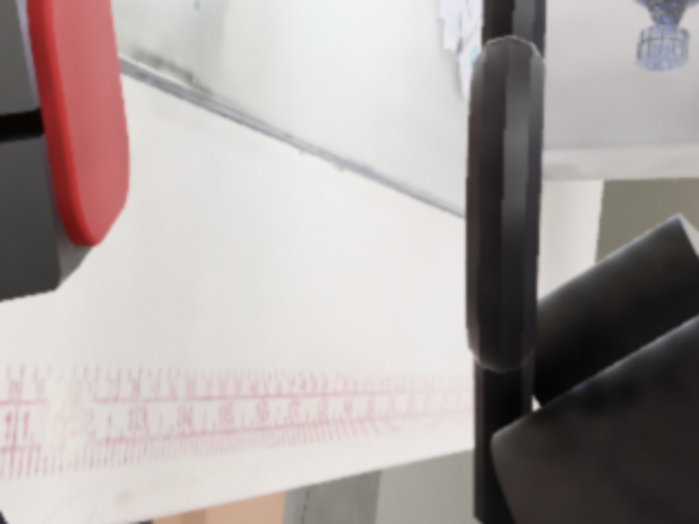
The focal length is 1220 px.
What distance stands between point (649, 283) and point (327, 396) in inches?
10.32

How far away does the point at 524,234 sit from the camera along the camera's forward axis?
5.98 inches

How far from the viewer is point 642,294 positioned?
20.7 cm

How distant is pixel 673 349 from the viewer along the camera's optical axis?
0.17m

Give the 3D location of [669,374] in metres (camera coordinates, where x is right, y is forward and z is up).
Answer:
(0.044, 0.165, -0.015)

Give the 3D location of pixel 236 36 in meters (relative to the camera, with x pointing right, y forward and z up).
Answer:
(-0.032, 0.371, 0.065)

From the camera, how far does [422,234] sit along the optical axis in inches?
21.43

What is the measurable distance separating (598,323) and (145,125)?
0.16 m

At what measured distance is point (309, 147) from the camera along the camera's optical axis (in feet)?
1.40

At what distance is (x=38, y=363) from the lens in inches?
11.63

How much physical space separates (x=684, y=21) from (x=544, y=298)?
0.37 metres

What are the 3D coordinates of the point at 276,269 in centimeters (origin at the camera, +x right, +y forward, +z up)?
(-2.3, 40.9, -0.3)

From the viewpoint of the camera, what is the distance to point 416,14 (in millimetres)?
511

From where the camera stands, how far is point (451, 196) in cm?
57.5

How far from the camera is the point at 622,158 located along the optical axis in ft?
2.00

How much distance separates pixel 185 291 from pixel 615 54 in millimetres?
290
